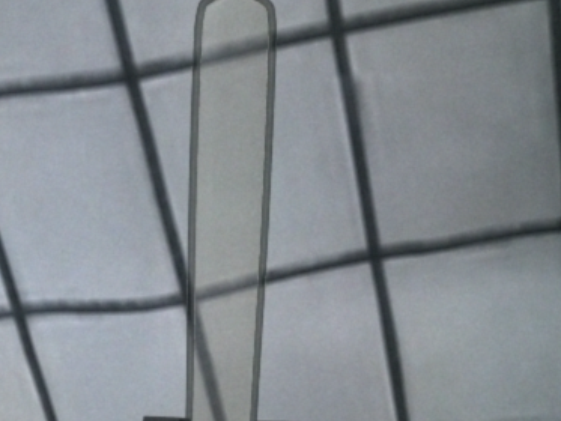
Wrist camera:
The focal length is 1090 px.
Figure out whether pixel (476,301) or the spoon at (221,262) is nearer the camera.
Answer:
spoon at (221,262)
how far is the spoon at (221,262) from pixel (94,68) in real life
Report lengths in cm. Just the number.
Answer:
7
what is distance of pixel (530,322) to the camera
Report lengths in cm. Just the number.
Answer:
22
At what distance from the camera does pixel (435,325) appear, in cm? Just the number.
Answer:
23
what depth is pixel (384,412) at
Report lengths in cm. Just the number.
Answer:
23
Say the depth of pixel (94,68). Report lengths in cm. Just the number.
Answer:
19
